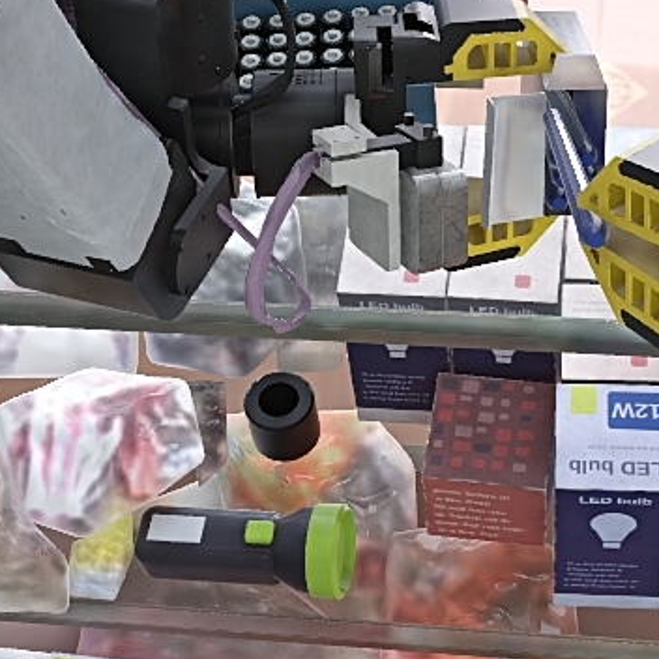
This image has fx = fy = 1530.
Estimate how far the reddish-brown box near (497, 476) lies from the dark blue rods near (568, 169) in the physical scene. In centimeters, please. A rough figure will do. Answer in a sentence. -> That's roughly 48 centimetres.
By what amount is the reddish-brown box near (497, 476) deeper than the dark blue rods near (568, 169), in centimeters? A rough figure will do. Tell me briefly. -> Just about 45 centimetres.
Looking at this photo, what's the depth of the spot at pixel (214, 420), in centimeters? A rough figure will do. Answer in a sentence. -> That's 113 centimetres.
